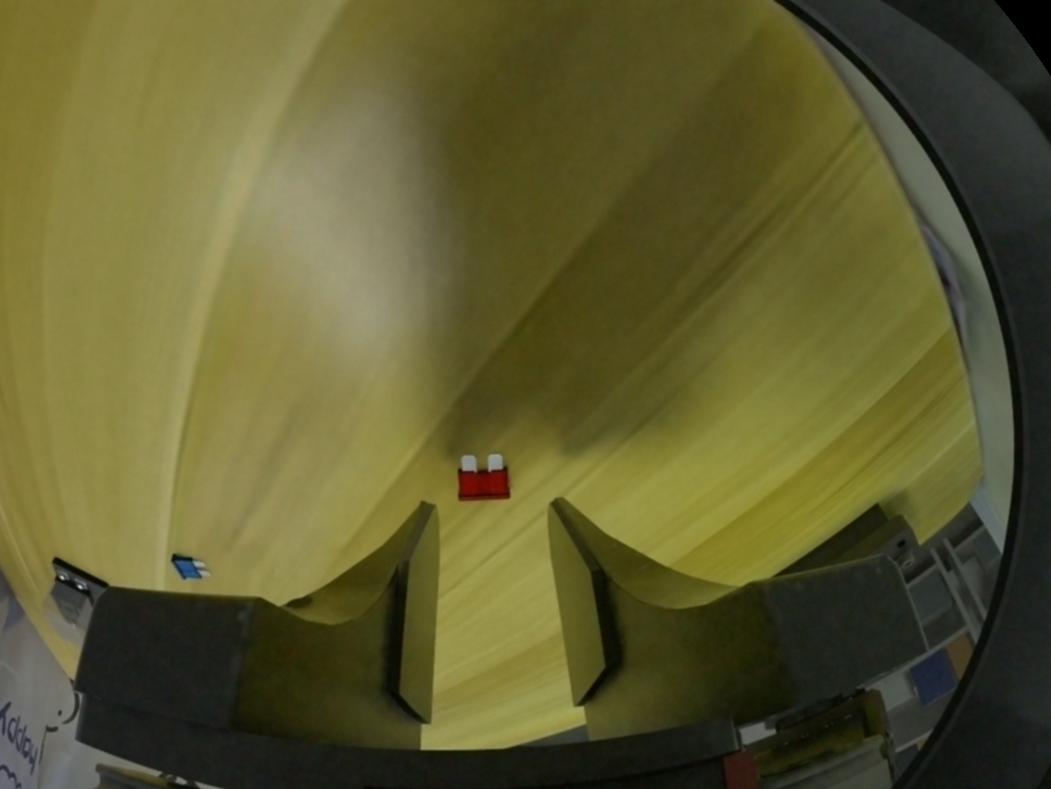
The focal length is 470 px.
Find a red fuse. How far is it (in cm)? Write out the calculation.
Position in the image: (491, 486)
Edge pixels: (458, 478), (507, 476)
Apparent size = √((507 − 458)² + (478 − 476)²) = 49 px
Physical size ≈ 1.8 cm
Depth = focal length × physical size ÷ apparent size = 470 × 1.8 ÷ 49 = 17.3 cm
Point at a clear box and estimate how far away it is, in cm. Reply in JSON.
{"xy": [69, 626], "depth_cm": 22.7}
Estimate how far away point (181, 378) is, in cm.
14.1
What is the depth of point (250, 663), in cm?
3.3
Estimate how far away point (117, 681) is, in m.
0.030
